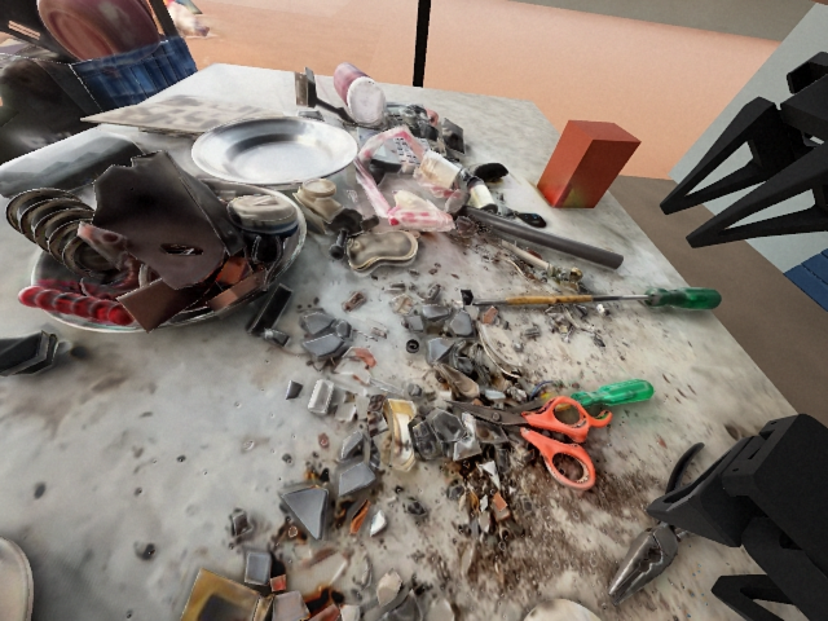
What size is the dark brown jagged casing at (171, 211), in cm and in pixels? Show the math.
Actual size ≈ 10.9 cm
Opposite edges: (120, 270), (199, 179)
Size in pixels = √((199 - 120)² + (270 - 179)²) = 121 px
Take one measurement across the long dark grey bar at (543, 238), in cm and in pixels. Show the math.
Actual size ≈ 25.2 cm
Opposite edges: (446, 200), (616, 268)
Size in pixels = √((616 - 446)² + (268 - 200)²) = 183 px
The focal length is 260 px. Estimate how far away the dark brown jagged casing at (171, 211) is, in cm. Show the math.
Depth = focal length · actual size / size in pixels = 260 · 10.9 / 121 = 23.4 cm
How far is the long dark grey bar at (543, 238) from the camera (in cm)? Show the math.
Depth = focal length · actual size / size in pixels = 260 · 25.2 / 183 = 35.8 cm
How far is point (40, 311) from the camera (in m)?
0.246
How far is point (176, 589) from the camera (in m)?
0.152
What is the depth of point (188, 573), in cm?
15.6
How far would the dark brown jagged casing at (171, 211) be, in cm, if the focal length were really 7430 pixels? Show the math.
Depth = focal length · actual size / size in pixels = 7430 · 10.9 / 121 = 669.3 cm
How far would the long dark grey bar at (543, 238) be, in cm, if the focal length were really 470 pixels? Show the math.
Depth = focal length · actual size / size in pixels = 470 · 25.2 / 183 = 64.7 cm
